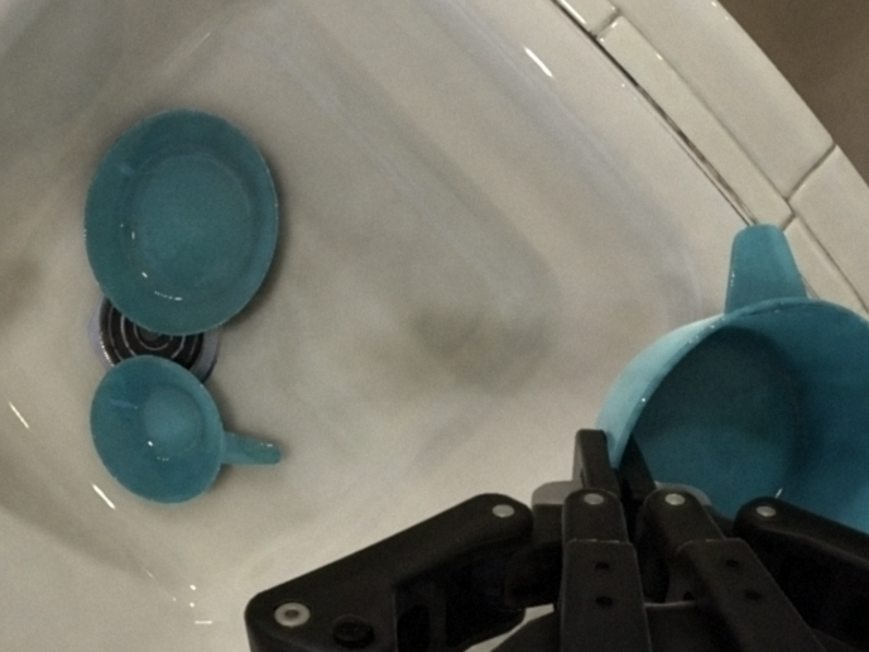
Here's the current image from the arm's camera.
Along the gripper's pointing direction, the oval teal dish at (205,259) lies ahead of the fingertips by 9.2 inches.
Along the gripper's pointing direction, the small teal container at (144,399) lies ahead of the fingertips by 8.3 inches.
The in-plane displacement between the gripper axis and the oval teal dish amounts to 9.2 inches left and 1.0 inches up.
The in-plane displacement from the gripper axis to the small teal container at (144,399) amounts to 11.2 inches left and 2.8 inches down.
